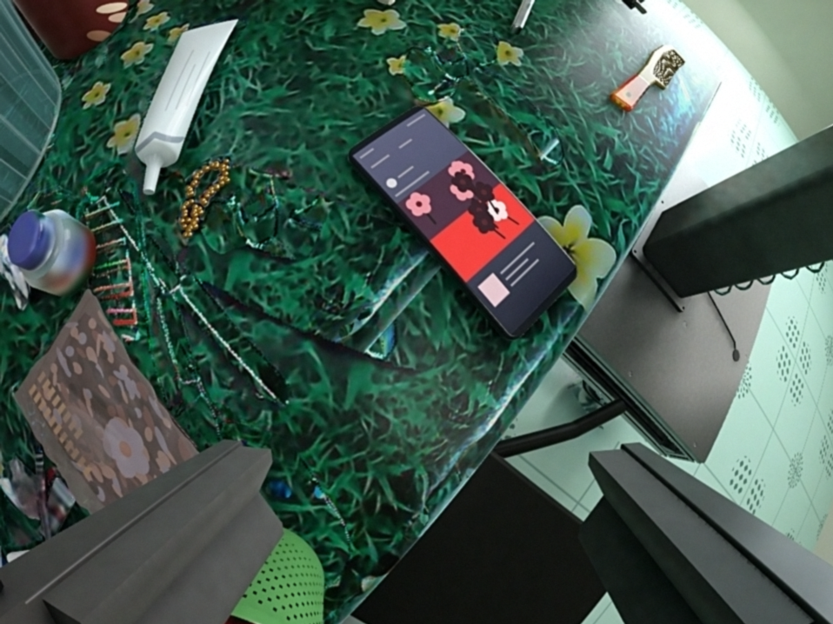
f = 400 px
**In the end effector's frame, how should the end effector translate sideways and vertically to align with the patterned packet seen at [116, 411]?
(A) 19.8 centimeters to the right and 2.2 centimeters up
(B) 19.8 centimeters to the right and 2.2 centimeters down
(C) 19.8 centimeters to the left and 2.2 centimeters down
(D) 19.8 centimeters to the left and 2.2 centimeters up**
(C) 19.8 centimeters to the left and 2.2 centimeters down

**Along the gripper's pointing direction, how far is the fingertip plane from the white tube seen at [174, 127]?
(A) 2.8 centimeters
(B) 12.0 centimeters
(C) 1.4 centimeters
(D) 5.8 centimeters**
(B) 12.0 centimeters

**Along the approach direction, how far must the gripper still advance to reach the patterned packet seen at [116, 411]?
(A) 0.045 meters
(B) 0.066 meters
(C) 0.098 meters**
(C) 0.098 meters

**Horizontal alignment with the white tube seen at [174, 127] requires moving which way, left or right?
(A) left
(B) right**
(A) left

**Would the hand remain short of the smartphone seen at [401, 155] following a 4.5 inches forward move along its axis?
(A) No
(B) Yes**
(B) Yes

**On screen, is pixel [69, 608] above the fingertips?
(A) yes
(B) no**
(B) no

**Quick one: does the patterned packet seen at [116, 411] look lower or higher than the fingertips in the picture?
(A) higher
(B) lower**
(A) higher

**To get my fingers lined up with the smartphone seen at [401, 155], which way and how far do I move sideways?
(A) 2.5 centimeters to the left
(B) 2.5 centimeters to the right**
(A) 2.5 centimeters to the left

